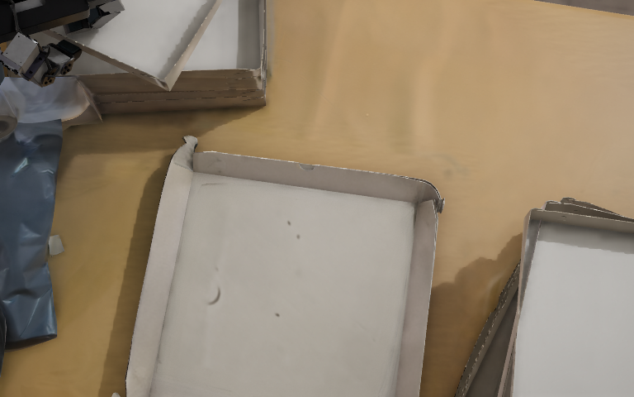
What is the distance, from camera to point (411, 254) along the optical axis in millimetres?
1076

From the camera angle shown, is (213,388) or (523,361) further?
(213,388)

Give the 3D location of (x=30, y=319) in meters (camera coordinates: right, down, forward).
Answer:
(-0.396, 0.167, 1.052)

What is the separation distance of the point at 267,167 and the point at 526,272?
38.3cm

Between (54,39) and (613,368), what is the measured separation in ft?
2.846

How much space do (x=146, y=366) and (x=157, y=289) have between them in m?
0.104

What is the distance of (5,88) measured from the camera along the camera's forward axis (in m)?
0.984

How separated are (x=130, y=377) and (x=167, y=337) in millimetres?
73

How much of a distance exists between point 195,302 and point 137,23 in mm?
383

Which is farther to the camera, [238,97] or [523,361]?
[238,97]

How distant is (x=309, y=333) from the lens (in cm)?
104.9

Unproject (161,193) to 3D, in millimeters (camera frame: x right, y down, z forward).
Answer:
(-223, -7, 1090)

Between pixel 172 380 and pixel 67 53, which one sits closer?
pixel 67 53

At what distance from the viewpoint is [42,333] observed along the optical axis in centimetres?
106.4

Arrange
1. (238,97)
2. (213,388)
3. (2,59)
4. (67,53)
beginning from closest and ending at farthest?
(2,59) → (67,53) → (213,388) → (238,97)

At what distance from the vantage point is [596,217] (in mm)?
948

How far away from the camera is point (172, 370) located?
1.037 m

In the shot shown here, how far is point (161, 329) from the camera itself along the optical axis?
41.38 inches

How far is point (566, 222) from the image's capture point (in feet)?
3.215

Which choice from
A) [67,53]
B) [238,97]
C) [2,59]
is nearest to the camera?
[2,59]

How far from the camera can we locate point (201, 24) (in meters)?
0.967

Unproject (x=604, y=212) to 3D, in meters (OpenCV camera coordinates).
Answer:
(0.372, 0.019, 0.982)

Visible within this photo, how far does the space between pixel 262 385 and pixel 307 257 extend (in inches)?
7.29
